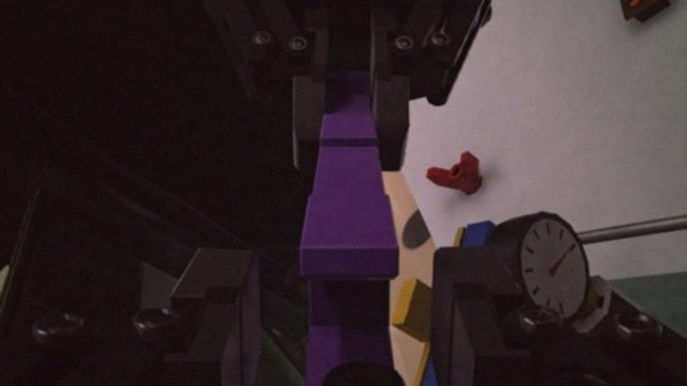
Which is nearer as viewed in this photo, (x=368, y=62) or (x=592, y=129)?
(x=592, y=129)

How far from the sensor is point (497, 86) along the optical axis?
717 millimetres

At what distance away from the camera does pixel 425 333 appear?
38.1 cm

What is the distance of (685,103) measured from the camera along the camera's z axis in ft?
1.74

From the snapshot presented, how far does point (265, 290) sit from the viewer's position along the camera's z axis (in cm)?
183.2

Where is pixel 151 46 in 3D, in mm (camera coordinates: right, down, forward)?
(-443, -339, 1815)

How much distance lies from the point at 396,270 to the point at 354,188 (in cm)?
3.8

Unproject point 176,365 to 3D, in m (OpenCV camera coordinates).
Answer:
(-0.016, 0.017, 0.076)

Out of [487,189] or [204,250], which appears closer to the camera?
[204,250]

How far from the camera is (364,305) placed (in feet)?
0.38

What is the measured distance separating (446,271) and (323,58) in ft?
0.39

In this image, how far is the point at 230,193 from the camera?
205.6cm

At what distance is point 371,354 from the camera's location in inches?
4.27

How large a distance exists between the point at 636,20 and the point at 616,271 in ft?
0.74

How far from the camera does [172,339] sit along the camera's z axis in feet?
0.26

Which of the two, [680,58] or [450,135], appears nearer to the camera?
[680,58]

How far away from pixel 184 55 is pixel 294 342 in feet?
2.49
